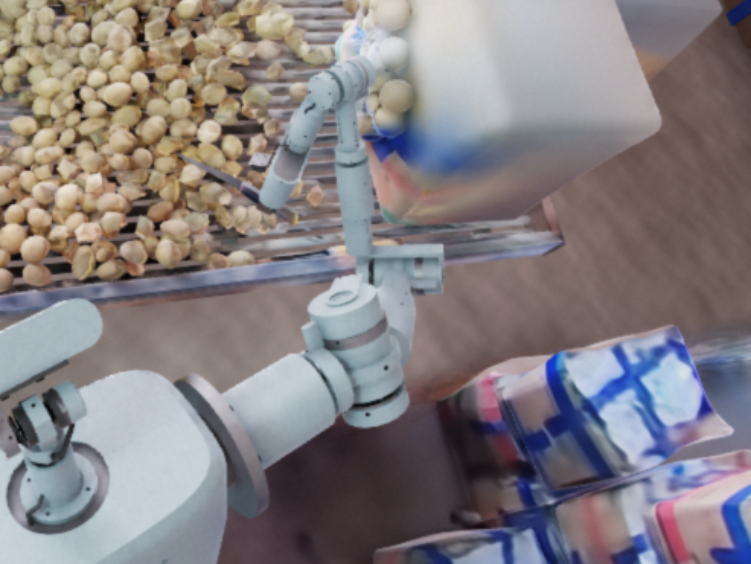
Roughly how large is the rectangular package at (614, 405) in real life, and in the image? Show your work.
True size ≈ 53.3 cm
Edge pixels: (525, 443), (696, 371)
Size in pixels = √((696 − 525)² + (443 − 371)²) = 186 px
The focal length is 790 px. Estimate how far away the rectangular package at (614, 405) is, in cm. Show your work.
Distance = focal length × true size ÷ size in pixels = 790 × 53.3 ÷ 186 = 226.4 cm
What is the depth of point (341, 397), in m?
0.887
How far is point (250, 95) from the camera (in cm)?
158.5
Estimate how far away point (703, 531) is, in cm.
183.6
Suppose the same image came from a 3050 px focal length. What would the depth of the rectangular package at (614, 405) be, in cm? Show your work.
Distance = focal length × true size ÷ size in pixels = 3050 × 53.3 ÷ 186 = 874.0 cm
